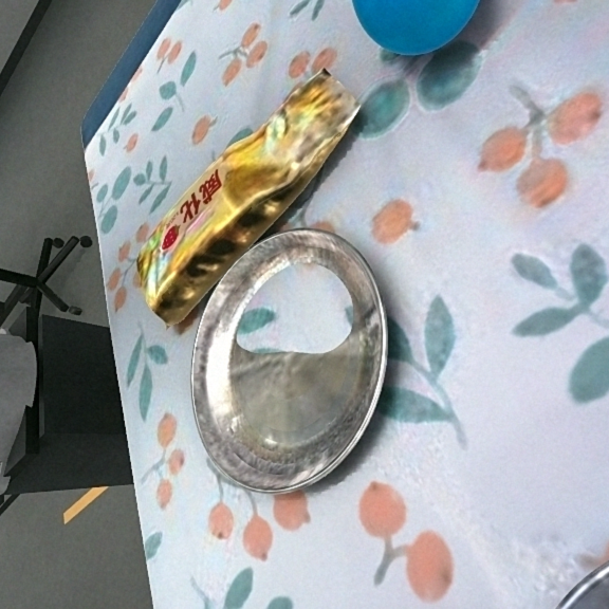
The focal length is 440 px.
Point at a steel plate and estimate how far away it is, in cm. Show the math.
Location: (280, 416)
Opposite edges: (262, 493), (315, 228)
Apparent size = √((315 − 262)² + (493 − 228)²) = 270 px
Actual size ≈ 13.7 cm
Distance = focal length × actual size / apparent size = 440 × 13.7 / 270 = 22.3 cm
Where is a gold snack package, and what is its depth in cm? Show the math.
Location: (167, 281)
Opposite edges: (144, 297), (343, 85)
Apparent size = √((343 − 144)² + (297 − 85)²) = 291 px
Actual size ≈ 17.9 cm
Distance = focal length × actual size / apparent size = 440 × 17.9 / 291 = 27.1 cm
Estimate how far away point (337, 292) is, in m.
0.230
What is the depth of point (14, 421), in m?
0.413
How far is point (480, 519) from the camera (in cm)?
16.4
